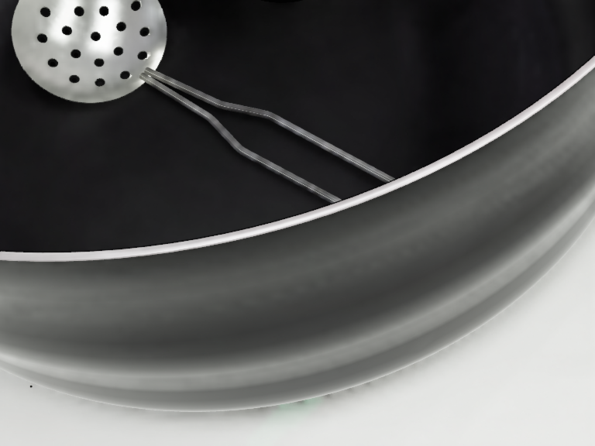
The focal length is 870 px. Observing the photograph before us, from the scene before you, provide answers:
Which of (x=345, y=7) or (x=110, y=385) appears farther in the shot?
(x=345, y=7)

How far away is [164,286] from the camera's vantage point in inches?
5.71

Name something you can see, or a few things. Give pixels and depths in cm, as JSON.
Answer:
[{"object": "small skimmer", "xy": [24, 46], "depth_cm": 28.5}]

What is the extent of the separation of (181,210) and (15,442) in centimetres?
8.0

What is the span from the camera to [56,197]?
0.271 meters

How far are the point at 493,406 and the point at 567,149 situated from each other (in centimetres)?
8.4

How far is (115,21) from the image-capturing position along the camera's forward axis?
11.68 inches

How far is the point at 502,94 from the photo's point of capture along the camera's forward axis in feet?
0.885

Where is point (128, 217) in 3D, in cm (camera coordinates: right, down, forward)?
(-5.1, -0.2, 26.4)

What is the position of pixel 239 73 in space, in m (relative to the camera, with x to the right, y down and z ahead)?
(-0.019, -0.050, 0.287)

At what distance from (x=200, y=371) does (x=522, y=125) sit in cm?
8.2

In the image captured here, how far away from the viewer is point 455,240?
163mm

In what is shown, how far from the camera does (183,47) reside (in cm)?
29.5

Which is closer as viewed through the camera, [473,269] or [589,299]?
[473,269]

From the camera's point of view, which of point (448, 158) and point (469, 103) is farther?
point (469, 103)

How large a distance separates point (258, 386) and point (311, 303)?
0.040 meters

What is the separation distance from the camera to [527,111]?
0.140m

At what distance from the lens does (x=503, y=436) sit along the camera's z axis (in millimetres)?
219
